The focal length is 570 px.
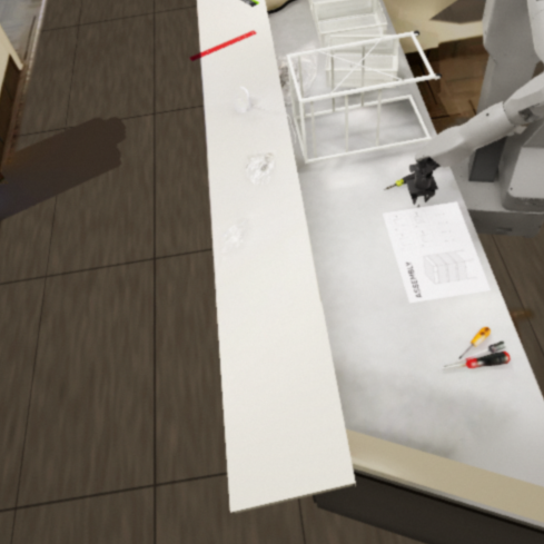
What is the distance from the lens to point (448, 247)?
205.4cm

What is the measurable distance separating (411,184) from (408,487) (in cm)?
105.4

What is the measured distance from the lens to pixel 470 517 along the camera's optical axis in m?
1.664

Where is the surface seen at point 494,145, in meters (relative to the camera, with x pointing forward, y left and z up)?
(2.618, -1.044, 0.596)

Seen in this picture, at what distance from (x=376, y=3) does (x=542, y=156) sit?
113.0 centimetres

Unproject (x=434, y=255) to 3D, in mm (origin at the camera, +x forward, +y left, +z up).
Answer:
(2042, -592, 61)

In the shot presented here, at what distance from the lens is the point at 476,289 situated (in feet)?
6.380

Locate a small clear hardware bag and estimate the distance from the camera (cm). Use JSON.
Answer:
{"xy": [257, 175], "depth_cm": 191.9}

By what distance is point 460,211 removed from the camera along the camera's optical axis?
2.137 metres

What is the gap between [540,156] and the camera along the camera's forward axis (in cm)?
260.5

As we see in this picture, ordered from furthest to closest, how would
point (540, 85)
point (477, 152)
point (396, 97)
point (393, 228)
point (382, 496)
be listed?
point (477, 152)
point (396, 97)
point (393, 228)
point (382, 496)
point (540, 85)

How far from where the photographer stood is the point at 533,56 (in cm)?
217.4

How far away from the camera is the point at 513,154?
267.7 centimetres

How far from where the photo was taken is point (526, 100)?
167.5 centimetres

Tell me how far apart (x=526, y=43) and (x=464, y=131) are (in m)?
0.627

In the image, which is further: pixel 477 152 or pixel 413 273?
pixel 477 152

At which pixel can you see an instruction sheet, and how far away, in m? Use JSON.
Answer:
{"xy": [439, 246], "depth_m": 2.061}

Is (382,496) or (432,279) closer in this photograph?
(382,496)

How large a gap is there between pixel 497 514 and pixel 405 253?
905 mm
